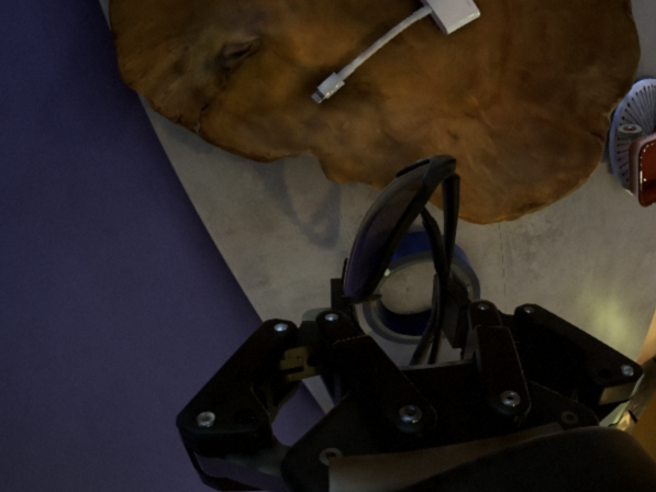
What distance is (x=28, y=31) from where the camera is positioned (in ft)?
0.427

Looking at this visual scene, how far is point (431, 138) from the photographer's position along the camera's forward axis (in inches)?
7.49

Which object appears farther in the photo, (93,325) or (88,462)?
(93,325)

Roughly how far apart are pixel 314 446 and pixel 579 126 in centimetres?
21.7

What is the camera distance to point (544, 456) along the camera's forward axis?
3.1cm

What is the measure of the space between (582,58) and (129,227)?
0.316 metres

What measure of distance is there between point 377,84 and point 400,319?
193 mm

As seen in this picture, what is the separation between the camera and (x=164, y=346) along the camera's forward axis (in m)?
0.207

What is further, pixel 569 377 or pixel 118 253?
pixel 118 253

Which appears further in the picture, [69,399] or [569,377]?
[69,399]

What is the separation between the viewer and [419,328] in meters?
0.278

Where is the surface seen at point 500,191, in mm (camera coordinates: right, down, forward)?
(106, -34, 188)

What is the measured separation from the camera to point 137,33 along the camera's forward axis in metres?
0.150

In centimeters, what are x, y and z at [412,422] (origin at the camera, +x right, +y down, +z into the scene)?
(1.8, 3.8, 6.5)

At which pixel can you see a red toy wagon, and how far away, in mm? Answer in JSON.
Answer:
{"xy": [653, 156], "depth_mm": 163}

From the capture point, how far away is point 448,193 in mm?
126

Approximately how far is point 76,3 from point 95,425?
310 mm

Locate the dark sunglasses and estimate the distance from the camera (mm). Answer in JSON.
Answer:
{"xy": [373, 266], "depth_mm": 120}

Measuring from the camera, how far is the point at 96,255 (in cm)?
17.4
